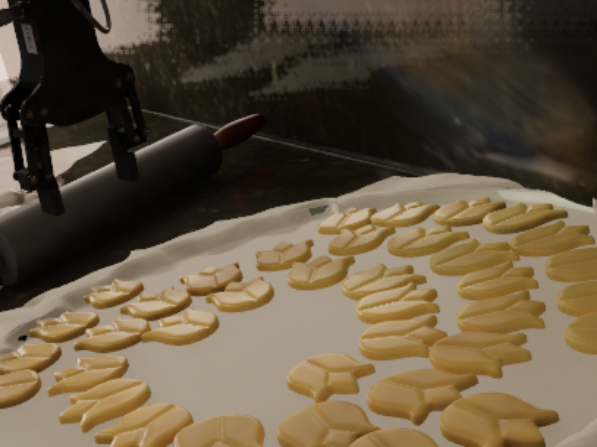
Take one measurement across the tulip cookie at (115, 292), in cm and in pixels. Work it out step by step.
Actual size ~ 3.6 cm
Edge pixels: (90, 305), (139, 281)
Apparent size = sqrt((139 - 90)**2 + (305 - 281)**2) = 55 px
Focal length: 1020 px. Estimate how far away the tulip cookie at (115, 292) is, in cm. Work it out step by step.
Depth = focal length * actual size / apparent size = 1020 * 3.6 / 55 = 66.8 cm
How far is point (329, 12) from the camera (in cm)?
84.0
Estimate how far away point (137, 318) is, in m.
0.610
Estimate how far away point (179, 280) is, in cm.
66.9
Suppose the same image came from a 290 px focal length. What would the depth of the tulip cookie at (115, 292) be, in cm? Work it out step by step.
Depth = focal length * actual size / apparent size = 290 * 3.6 / 55 = 19.0 cm
